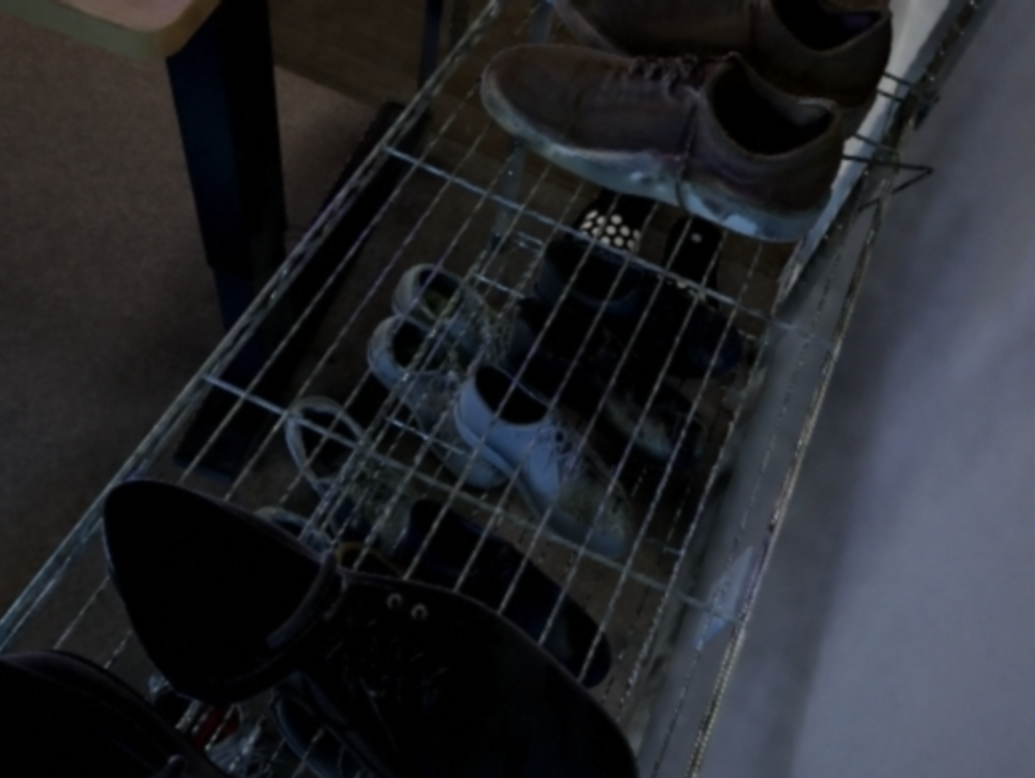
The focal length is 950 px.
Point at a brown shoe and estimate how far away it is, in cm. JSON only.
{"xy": [698, 115], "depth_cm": 69.5}
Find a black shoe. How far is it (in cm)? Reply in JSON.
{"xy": [282, 609], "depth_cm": 52.0}
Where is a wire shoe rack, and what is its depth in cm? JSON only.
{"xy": [740, 383], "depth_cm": 132.0}
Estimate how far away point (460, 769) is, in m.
0.47
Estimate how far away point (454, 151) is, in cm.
153.4
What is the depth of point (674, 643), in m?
1.13
